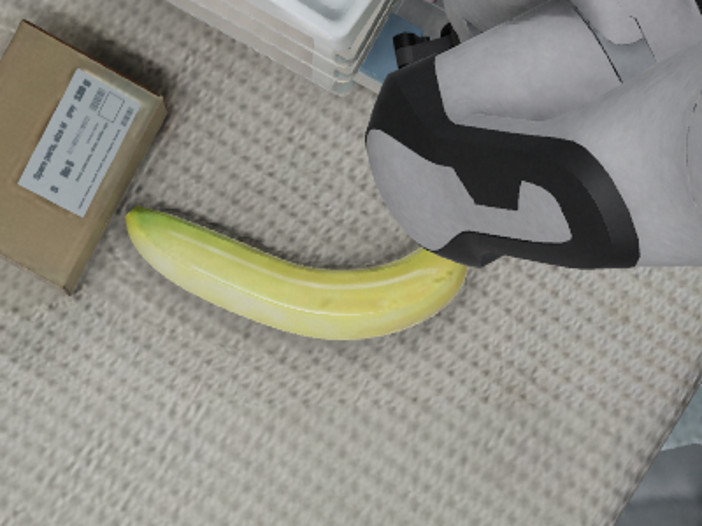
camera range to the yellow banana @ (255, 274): 2.19 meters
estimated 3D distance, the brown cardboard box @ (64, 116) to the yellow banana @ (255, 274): 0.13 meters
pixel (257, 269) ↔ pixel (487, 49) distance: 0.34 meters
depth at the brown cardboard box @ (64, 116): 2.17 meters
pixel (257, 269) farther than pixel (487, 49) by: 0.30 meters
